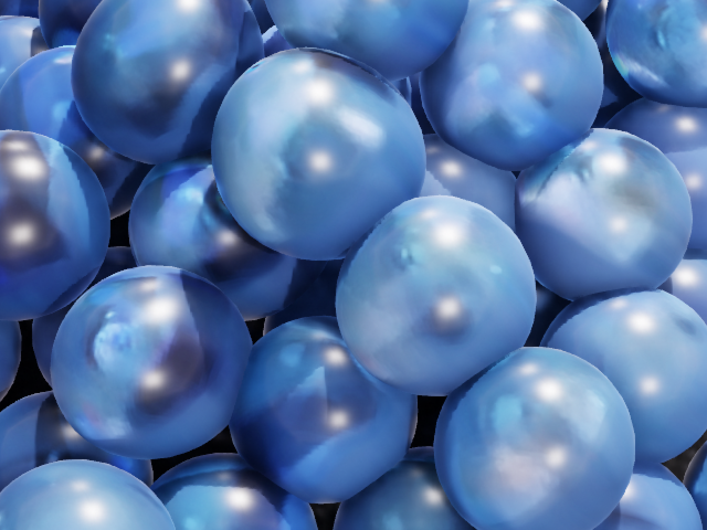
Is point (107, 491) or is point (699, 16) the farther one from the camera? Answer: point (699, 16)
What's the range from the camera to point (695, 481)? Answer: around 23.7 in
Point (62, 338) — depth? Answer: around 22.7 in
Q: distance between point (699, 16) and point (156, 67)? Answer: around 7.5 in
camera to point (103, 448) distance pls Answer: around 22.8 in
